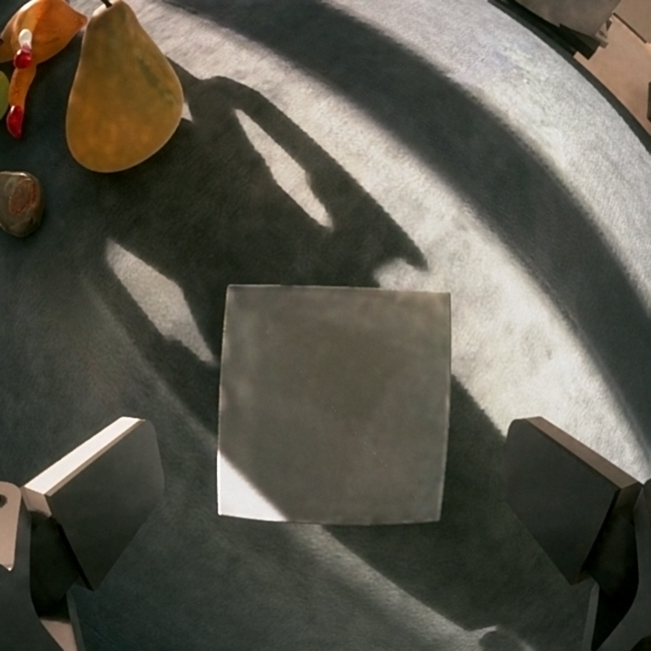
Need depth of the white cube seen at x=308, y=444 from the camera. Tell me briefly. Estimated at 8.9 centimetres.
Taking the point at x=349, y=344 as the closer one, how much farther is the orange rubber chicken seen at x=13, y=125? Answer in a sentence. The orange rubber chicken seen at x=13, y=125 is 6.4 centimetres farther back.
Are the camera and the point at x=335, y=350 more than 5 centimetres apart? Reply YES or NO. YES
